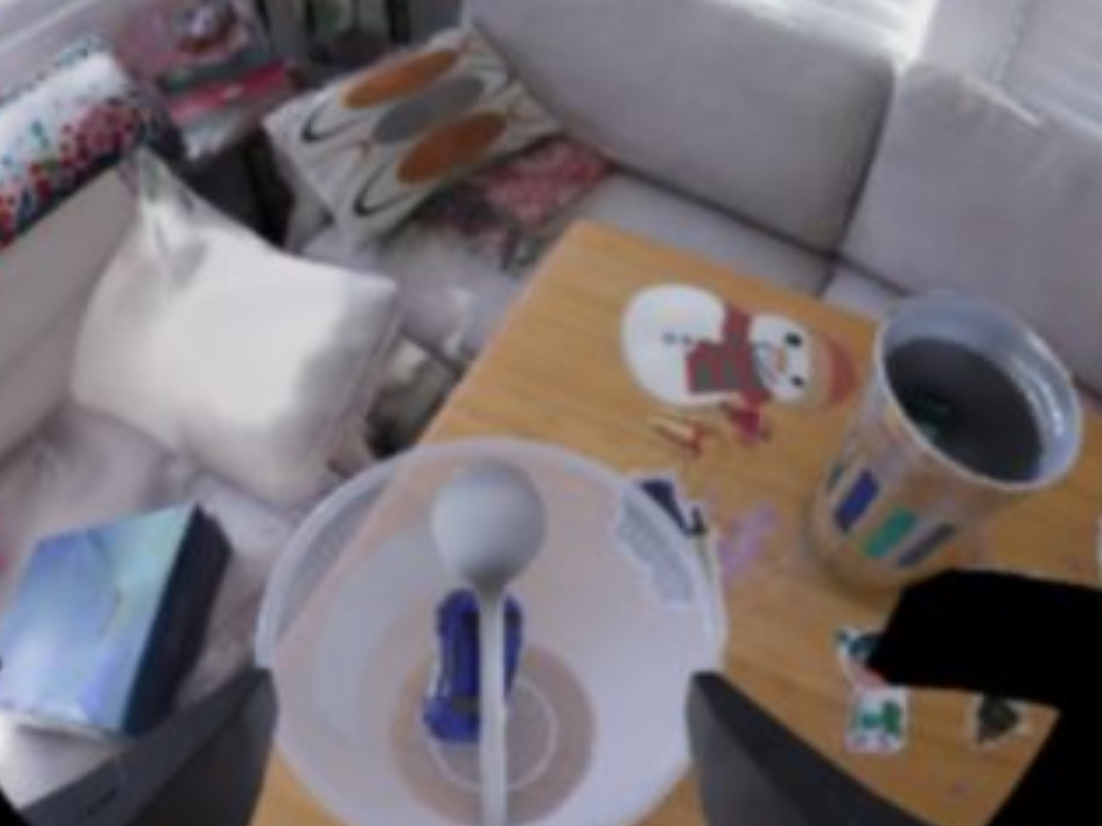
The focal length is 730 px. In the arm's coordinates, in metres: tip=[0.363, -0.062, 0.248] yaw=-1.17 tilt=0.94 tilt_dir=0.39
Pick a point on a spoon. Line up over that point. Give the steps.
Spoon: at (488, 533)
Going straight down, the gripper lands at: (490, 795)
Error right in the image ≈ 0.000 m
Error up in the image ≈ 0.075 m
Image right, in the arm's axes = (cos(yaw), sin(yaw)) = (cos(-1.17), sin(-1.17)) = (0.390, -0.921)
Image up, in the arm's axes = (-sin(yaw), cos(yaw)) = (0.921, 0.390)
Move = error right · image right + error up · image up = 0.000 · (0.390, -0.921) + 0.075 · (0.921, 0.390) = (0.069, 0.029) m
Goal = tip + move = (0.363, -0.062) + (0.069, 0.029) = (0.432, -0.033) m
Distance to move = √(0.069² + 0.029²) = 0.075 m
Lined up already (within 0.02 m)? 0.075 ≥ 0.02, so no
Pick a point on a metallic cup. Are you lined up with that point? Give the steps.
Metallic cup: at (879, 477)
Going straight down, the gripper lands at: (490, 795)
Error right in the image ≈ 0.153 m
Error up in the image ≈ 0.101 m
Image right, in the arm's axes = (cos(yaw), sin(yaw)) = (cos(-1.17), sin(-1.17)) = (0.390, -0.921)
Image up, in the arm's axes = (-sin(yaw), cos(yaw)) = (0.921, 0.390)
Move = error right · image right + error up · image up = 0.153 · (0.390, -0.921) + 0.101 · (0.921, 0.390) = (0.153, -0.102) m
Goal = tip + move = (0.363, -0.062) + (0.153, -0.102) = (0.516, -0.164) m
Distance to move = √(0.153² + (-0.102)²) = 0.184 m
Lined up (within 0.02 m)? 0.184 ≥ 0.02, so no
